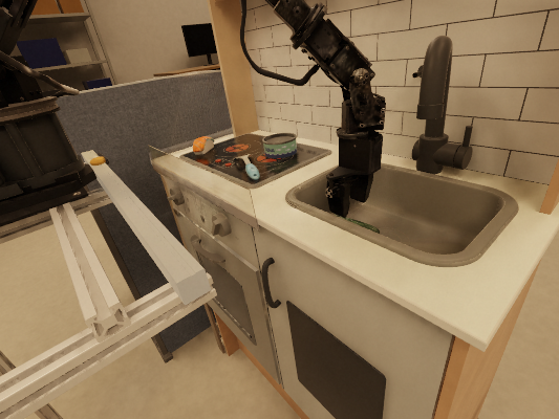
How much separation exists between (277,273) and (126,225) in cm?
56.9

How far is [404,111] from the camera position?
0.46 metres

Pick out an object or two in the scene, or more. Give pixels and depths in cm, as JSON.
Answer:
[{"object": "round container", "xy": [280, 145], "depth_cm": 53.9}, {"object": "tap", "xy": [464, 149], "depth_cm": 38.6}, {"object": "stove knob", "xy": [221, 220], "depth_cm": 47.0}, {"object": "oven door", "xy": [248, 299], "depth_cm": 54.5}]

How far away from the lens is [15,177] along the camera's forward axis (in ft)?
1.04

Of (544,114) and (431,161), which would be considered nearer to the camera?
(544,114)

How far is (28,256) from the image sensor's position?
1.66 meters

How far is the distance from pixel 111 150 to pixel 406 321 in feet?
2.48

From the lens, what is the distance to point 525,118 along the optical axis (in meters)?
0.35

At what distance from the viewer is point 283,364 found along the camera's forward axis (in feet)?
1.81

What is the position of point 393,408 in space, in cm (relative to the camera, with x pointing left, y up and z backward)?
(-12.7, -22.1, -32.9)

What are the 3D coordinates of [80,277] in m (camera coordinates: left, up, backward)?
(0.139, -0.047, -0.204)

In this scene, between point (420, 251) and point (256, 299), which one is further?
point (256, 299)

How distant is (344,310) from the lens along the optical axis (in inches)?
12.81

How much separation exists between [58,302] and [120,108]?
1.05 meters

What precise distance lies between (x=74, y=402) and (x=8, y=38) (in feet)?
3.39

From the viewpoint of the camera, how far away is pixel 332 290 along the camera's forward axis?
32.7 centimetres

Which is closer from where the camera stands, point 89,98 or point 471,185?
point 471,185

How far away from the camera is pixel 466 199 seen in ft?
1.25
